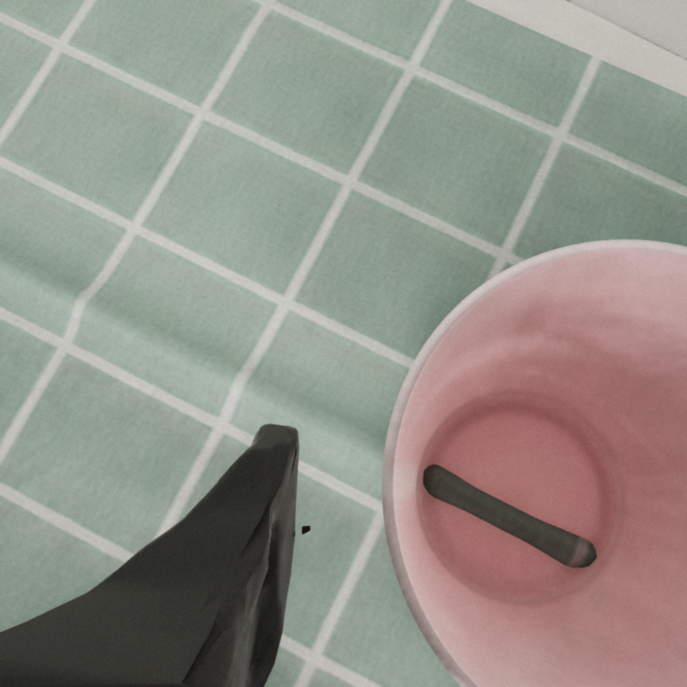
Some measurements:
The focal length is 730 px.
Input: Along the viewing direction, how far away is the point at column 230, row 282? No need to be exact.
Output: ~20 centimetres
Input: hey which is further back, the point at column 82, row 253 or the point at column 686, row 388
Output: the point at column 82, row 253
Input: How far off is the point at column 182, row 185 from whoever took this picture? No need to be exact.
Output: ~20 centimetres
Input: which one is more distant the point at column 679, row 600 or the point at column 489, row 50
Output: the point at column 489, row 50
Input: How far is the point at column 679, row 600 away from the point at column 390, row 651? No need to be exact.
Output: ~7 centimetres
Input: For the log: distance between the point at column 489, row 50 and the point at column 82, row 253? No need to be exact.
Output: ~13 centimetres
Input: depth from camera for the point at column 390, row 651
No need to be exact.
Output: ~18 centimetres
